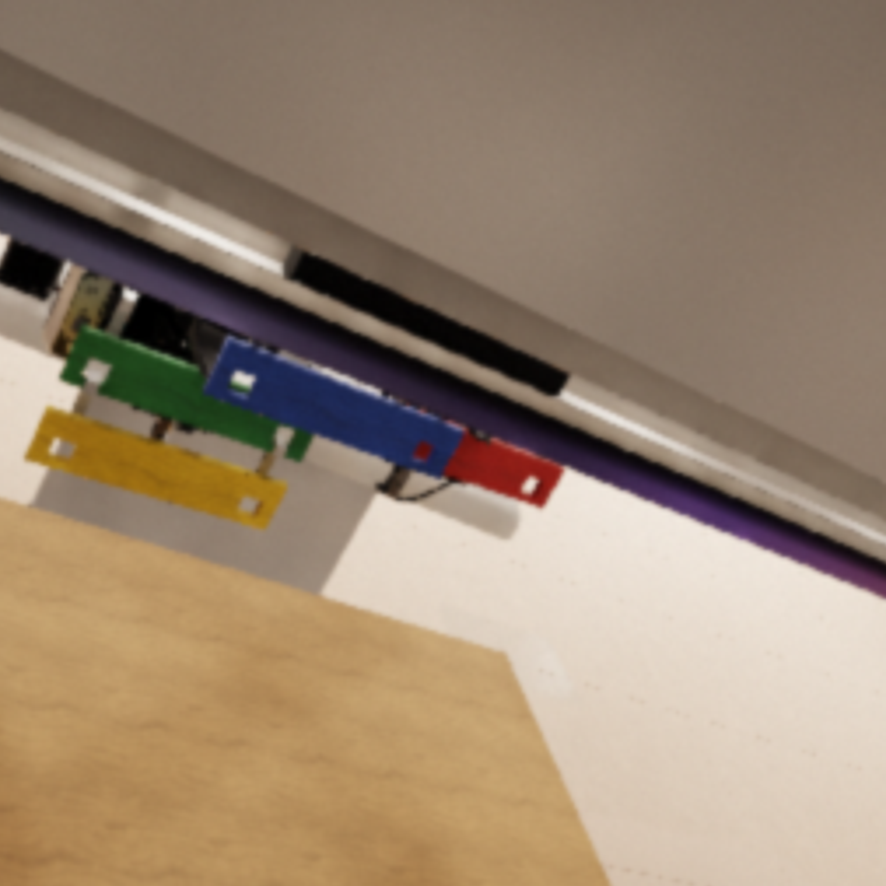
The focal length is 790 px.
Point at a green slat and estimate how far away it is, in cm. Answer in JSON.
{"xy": [180, 383], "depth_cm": 49.1}
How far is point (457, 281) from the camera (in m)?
0.355
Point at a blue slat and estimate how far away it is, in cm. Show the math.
Location: (348, 421)
Edge pixels: (217, 362), (451, 455)
Apparent span = √((451 - 217)² + (455 - 362)²) = 252 px
True span ≈ 15.8 cm
Distance from the camera = focal length · true span / apparent span = 790 · 15.8 / 252 = 49.5 cm
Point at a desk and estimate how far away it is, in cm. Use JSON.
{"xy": [180, 793], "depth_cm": 50.6}
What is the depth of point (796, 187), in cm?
38.2
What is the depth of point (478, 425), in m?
0.396
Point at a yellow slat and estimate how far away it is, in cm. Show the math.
Location: (187, 474)
Edge pixels: (45, 411), (286, 482)
Apparent span = √((286 - 45)² + (482 - 411)²) = 251 px
True span ≈ 15.8 cm
Distance from the camera = focal length · true span / apparent span = 790 · 15.8 / 251 = 49.7 cm
